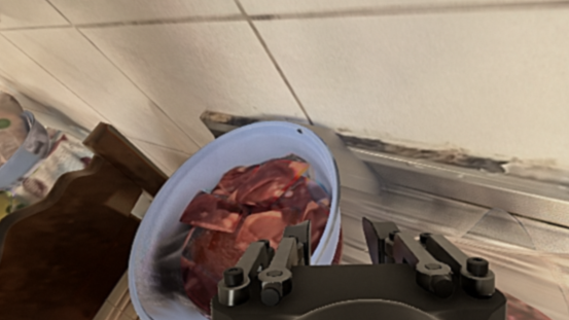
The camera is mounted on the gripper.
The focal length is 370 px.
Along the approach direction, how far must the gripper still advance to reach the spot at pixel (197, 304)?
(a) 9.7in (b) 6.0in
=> b
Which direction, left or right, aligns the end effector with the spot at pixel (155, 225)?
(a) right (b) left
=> b
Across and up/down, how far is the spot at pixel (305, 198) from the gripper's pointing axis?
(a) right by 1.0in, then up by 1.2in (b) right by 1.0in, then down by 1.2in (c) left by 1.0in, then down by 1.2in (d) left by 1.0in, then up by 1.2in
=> c
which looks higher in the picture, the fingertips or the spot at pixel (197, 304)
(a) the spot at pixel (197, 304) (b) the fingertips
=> b
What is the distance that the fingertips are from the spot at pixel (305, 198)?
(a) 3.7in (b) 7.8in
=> b
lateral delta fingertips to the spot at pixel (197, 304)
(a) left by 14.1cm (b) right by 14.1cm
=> a
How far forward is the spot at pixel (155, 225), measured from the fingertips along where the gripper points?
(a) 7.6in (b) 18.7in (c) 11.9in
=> a
